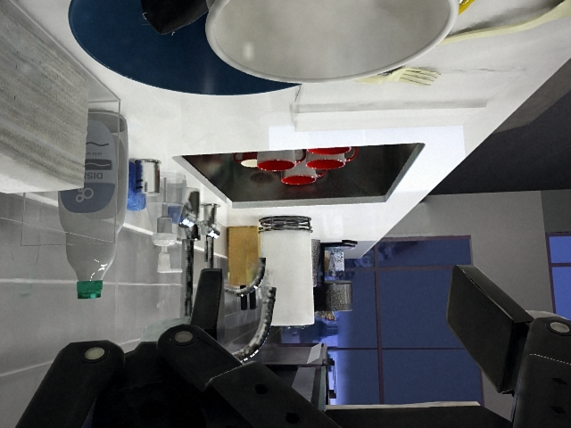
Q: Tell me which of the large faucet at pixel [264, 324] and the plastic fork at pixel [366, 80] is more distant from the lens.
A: The large faucet is the farther one.
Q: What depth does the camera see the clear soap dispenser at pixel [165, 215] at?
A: I'd say 91.2 centimetres.
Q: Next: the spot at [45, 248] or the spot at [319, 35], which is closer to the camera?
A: The spot at [319, 35] sits closer.
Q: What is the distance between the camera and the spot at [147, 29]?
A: About 35.9 centimetres.
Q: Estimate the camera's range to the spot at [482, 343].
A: 14.5 centimetres.
